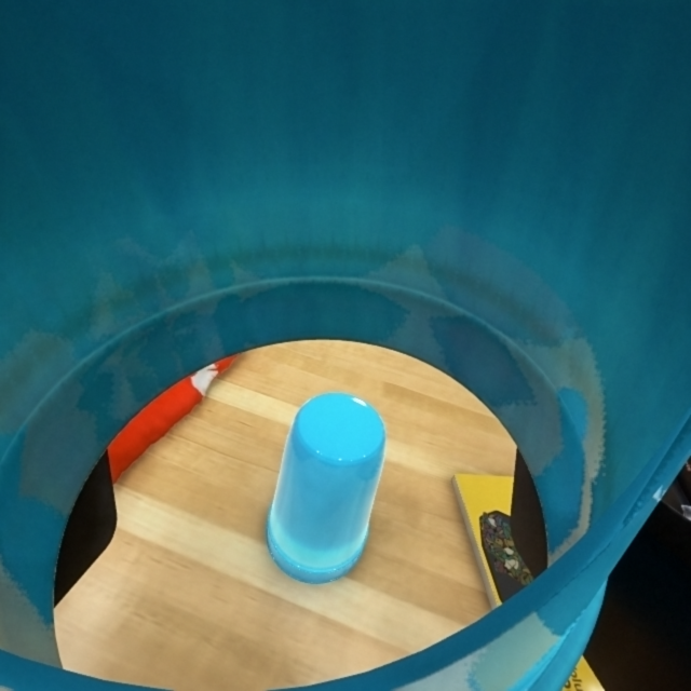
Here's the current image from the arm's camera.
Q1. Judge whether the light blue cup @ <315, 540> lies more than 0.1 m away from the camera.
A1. yes

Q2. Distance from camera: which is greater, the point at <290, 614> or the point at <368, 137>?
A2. point at <290, 614>

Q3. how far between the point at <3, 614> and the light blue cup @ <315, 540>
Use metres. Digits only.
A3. 0.210

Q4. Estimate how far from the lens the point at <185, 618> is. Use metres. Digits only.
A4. 0.225

